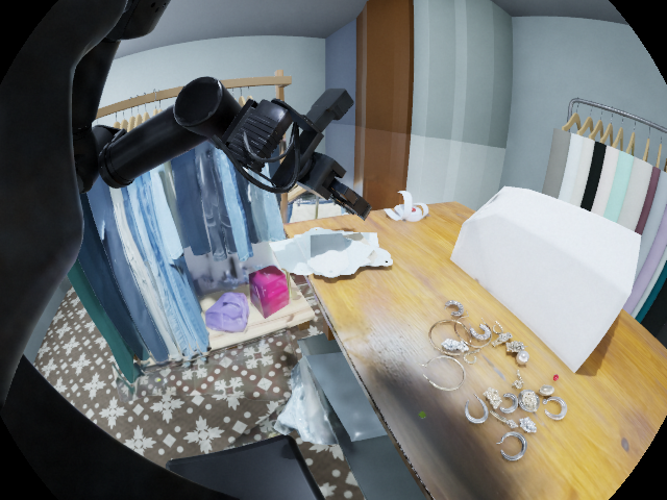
How far is the white tag near (356, 249) from where the picture was taken? Use mm. Answer in a sentence. The white tag near (356, 249) has a depth from the camera of 438 millimeters.
Depth of pixel (443, 446) from the viewer? Use mm. Tell me briefly. Pixel (443, 446) is at a depth of 168 millimeters.
What's the depth to the purple bag near (227, 315)? Use mm. Answer in a sentence. Relative to the camera, the purple bag near (227, 315) sits at a depth of 1247 millimeters.
From where the camera sits, does the white box near (589, 285) lie nearer than the pink product box near (269, 295)? yes
Kindly provide the distance between the pink product box near (269, 295) and the purple bag near (227, 315). Use mm. Answer in a sentence. The real-world distance between the pink product box near (269, 295) and the purple bag near (227, 315) is approximately 279 millimeters.
Estimate the real-world distance between the white box near (589, 285) and the white tag near (356, 249). Use mm. Answer in a sentence. Measured in 3D, the distance from the white box near (589, 285) to the white tag near (356, 249) is 360 millimeters.
